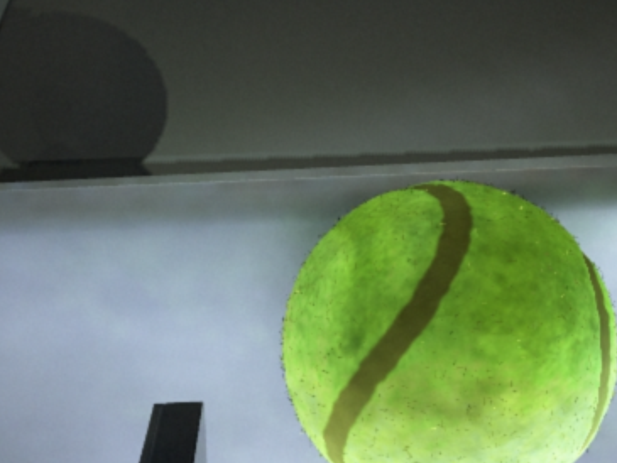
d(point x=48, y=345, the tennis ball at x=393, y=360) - 10.0 centimeters
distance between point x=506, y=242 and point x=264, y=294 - 7.3 centimeters
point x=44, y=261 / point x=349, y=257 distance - 7.7 centimeters
